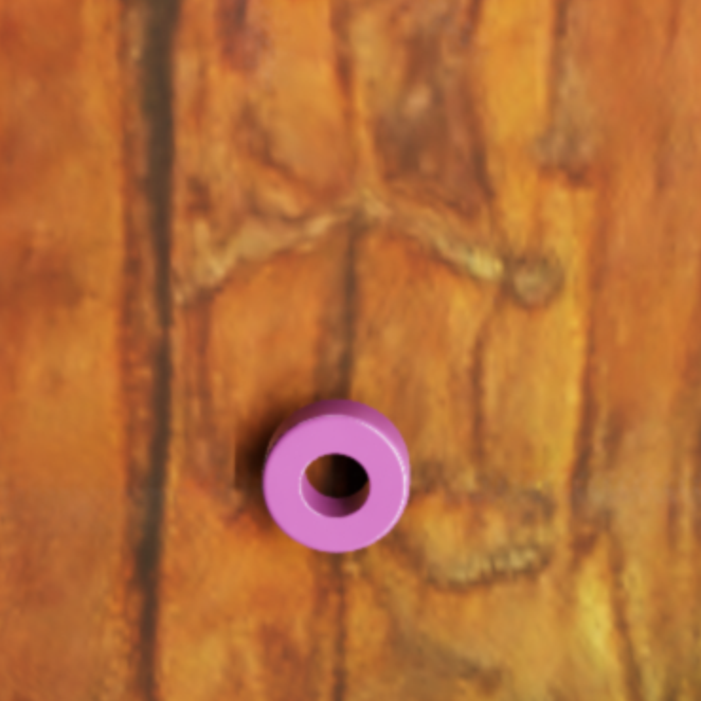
Q1. Range to point <550, 292>?
A. 16.5 inches
B. 67.2 inches
C. 33.3 inches
D. 8.2 inches
A1. D. 8.2 inches

Q2. Checking: how far is the small purple ring at <355, 527> from my camera right now?
A. 8.3 inches
B. 16.8 inches
C. 33.9 inches
A2. A. 8.3 inches

Q3. From where this photo was taken, how far away is point <419, 180>?
A. 4.2 inches
B. 8.1 inches
C. 2.2 inches
D. 1.1 inches
A3. B. 8.1 inches

Q4. What's the camera's distance to point <455, 97>?
A. 11.8 inches
B. 17.4 inches
C. 25.8 inches
D. 7.9 inches
A4. D. 7.9 inches

Q5. how far away is the small purple ring at <355, 527> from point <42, 648>
A. 2.1 inches
B. 0.6 inches
C. 1.1 inches
D. 3.8 inches
A5. A. 2.1 inches

Q6. Point <552, 213> is how far from the camera?
A. 8.1 inches
B. 4.3 inches
A6. A. 8.1 inches

Q7. Point <78, 88> is how far from the camera?
A. 8.0 inches
B. 17.6 inches
C. 5.4 inches
D. 11.9 inches
A7. A. 8.0 inches

